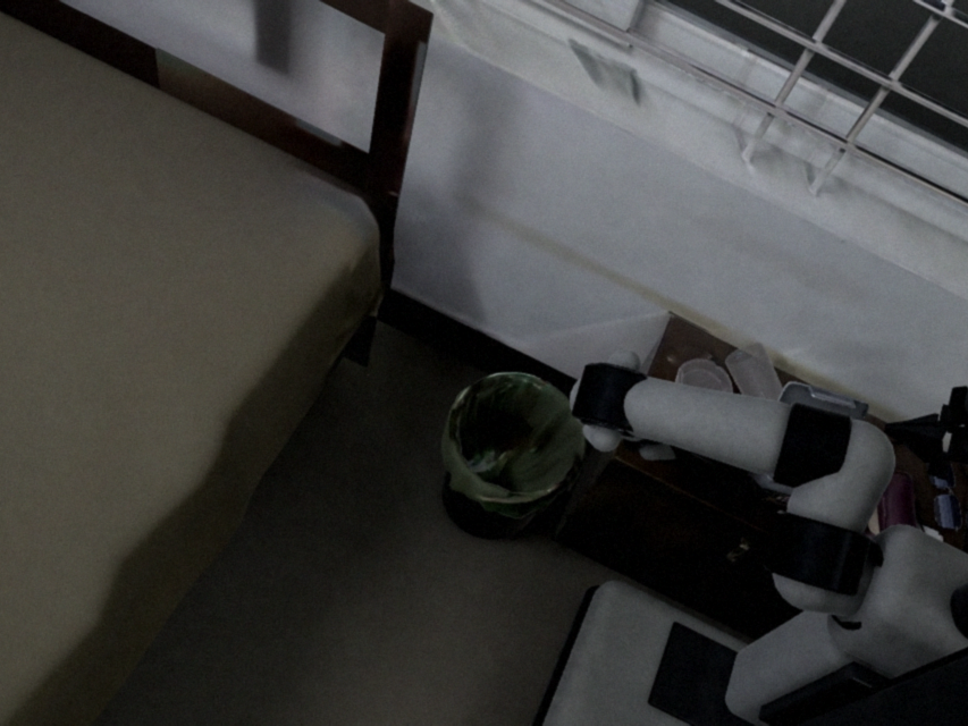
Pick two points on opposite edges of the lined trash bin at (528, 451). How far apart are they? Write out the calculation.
True span ≈ 25.0 cm
Endpoints: (449, 412), (578, 477)
Span in the image = √((578 − 449)² + (477 − 412)²) = 144 px
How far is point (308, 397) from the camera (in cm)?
141.7
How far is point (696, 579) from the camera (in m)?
1.64
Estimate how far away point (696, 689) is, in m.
1.49
